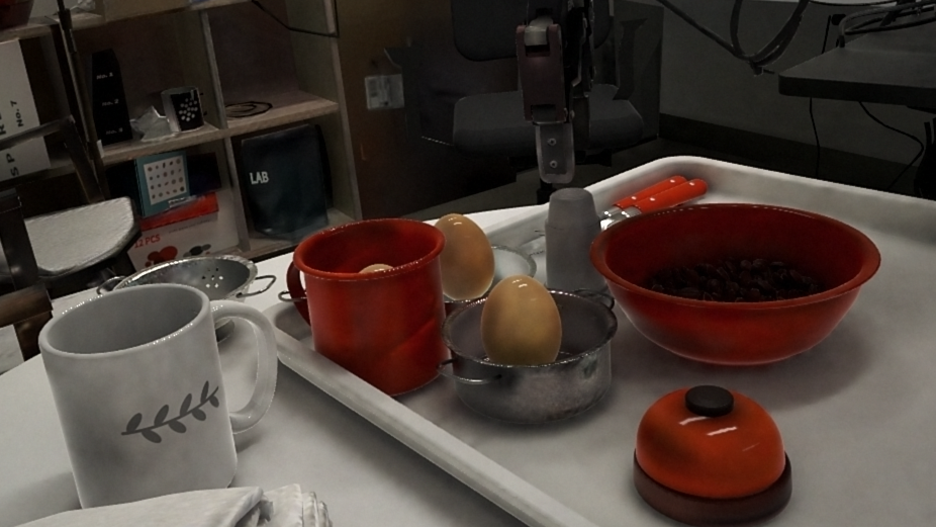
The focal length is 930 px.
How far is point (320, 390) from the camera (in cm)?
56.5
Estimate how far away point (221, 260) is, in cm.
68.7
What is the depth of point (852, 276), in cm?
54.4
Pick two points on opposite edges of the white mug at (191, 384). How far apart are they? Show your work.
True size: about 12.0 cm
Edges: (54, 406), (276, 372)
Size in pixels = sqrt((276 - 54)^2 + (406 - 372)^2) = 225 px
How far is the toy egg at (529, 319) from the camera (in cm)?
51.8
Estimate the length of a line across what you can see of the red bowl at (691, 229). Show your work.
True size: about 13.4 cm
Edges: (607, 285), (862, 285)
Size in pixels = 862 - 607 = 255 px
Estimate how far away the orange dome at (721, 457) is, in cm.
40.5
